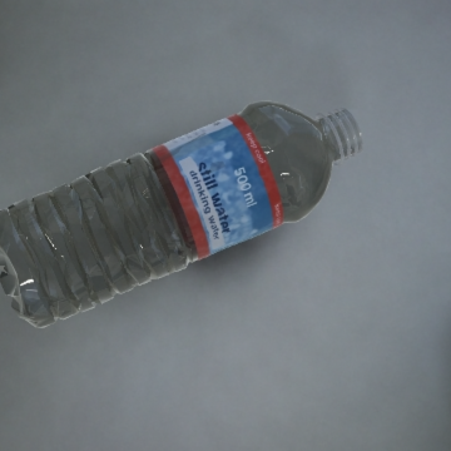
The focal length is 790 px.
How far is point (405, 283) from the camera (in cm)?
41.1
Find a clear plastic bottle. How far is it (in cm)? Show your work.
Position in the image: (184, 178)
Endpoints: (155, 146), (202, 258)
Apparent span = √((202 - 155)² + (258 - 146)²) = 121 px
Actual span ≈ 6.0 cm
Distance from the camera = focal length · actual span / apparent span = 790 · 6.0 / 121 = 39.2 cm
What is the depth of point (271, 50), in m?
0.481
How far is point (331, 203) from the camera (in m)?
0.435
